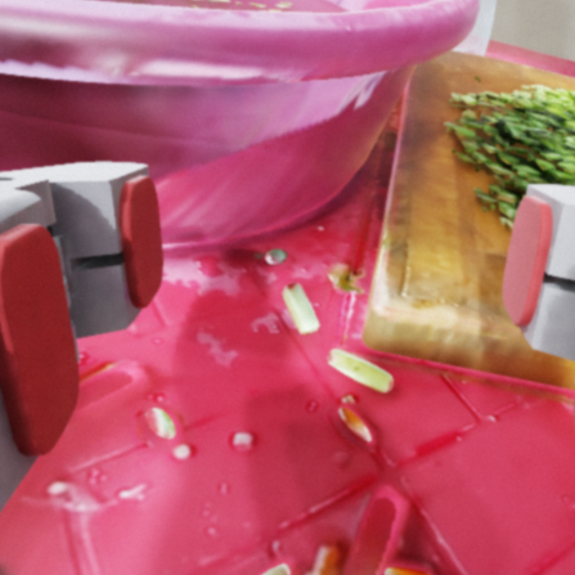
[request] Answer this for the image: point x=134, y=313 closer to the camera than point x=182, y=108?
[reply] Yes.
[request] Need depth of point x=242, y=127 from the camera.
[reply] Roughly 190 millimeters from the viewpoint.
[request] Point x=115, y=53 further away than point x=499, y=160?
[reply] No.
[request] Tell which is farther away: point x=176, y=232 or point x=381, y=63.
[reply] Point x=176, y=232, it's more distant.
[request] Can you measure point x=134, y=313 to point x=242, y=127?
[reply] It comes to 96 millimeters.
